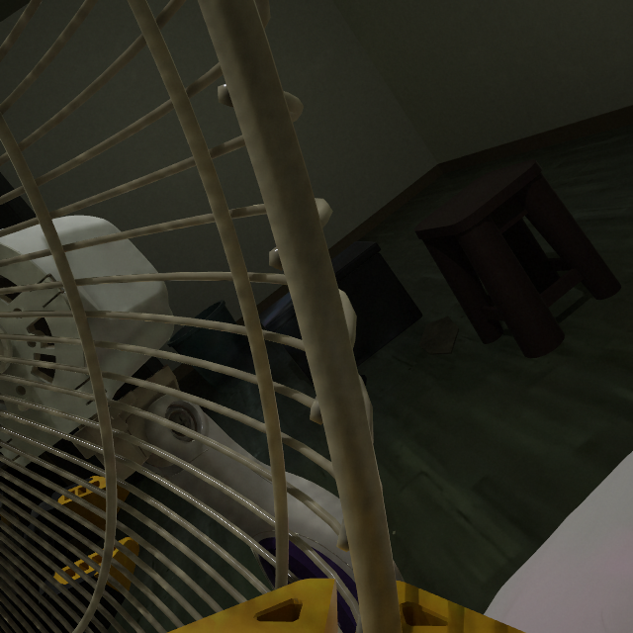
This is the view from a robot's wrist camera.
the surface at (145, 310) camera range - 16 inches.
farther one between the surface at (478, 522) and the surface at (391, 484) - The surface at (391, 484).
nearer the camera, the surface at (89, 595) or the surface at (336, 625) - The surface at (336, 625).
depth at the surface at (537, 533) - 47 inches.
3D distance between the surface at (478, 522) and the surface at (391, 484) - 15 inches.
